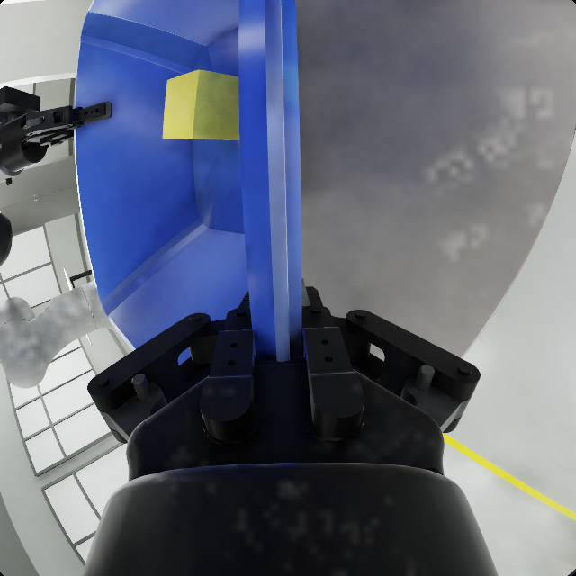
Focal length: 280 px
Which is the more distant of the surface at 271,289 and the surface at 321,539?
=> The surface at 271,289.
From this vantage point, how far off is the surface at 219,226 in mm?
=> 295 mm.
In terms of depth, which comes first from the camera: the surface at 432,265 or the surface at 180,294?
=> The surface at 432,265.
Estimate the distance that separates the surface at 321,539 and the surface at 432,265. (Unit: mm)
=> 215 mm.
